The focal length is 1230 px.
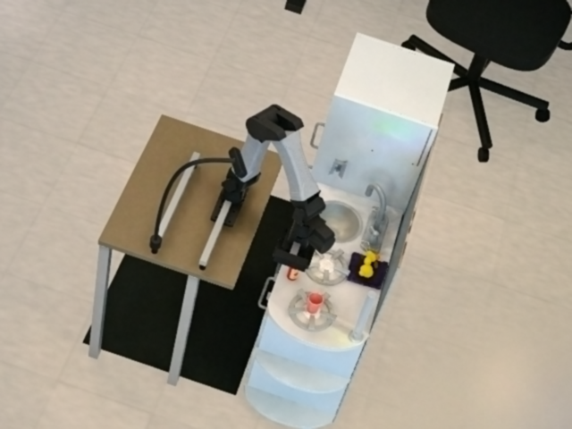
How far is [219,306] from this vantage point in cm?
403.3

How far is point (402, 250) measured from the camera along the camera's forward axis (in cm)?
325.9

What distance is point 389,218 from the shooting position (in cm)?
374.1

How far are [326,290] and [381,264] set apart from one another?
0.647 ft

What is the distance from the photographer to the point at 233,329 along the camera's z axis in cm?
398.5

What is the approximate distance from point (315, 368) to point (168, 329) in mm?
566

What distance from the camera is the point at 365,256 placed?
3.621 metres

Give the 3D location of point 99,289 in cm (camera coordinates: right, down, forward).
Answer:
(-53.8, 21.5, 354.5)

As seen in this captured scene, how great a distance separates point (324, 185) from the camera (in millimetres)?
3779

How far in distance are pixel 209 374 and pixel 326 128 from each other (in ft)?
2.877

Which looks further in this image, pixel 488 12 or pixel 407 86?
pixel 488 12

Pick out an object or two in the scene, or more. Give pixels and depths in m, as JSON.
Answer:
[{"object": "red cup", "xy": [316, 297], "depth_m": 3.441}, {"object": "spout", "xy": [382, 196], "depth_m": 3.579}]

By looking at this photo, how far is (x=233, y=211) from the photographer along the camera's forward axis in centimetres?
348.1

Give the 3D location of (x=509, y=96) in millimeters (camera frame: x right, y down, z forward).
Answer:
(872, -461, 4786)

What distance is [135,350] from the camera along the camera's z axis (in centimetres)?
386.8

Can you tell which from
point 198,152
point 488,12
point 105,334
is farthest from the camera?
point 488,12

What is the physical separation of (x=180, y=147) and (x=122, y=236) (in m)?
0.380

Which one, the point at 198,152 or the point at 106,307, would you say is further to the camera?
the point at 106,307
